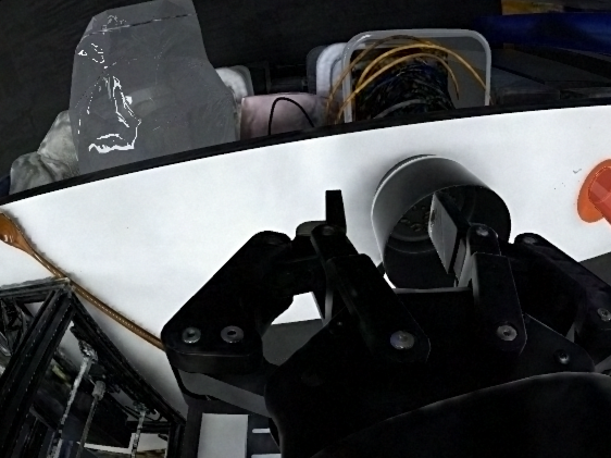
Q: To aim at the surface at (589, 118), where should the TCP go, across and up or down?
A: 29.7 centimeters right; 2.2 centimeters up.
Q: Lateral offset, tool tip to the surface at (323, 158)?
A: 3.0 centimeters left.
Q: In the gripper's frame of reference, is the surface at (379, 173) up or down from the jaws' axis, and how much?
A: 5.1 centimeters down.
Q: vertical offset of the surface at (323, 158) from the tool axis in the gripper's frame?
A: 3.3 centimeters down.
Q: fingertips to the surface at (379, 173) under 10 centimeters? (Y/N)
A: N.
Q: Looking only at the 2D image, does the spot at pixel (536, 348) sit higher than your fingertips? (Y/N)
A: N.
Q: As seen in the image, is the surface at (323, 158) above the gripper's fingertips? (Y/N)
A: Y.
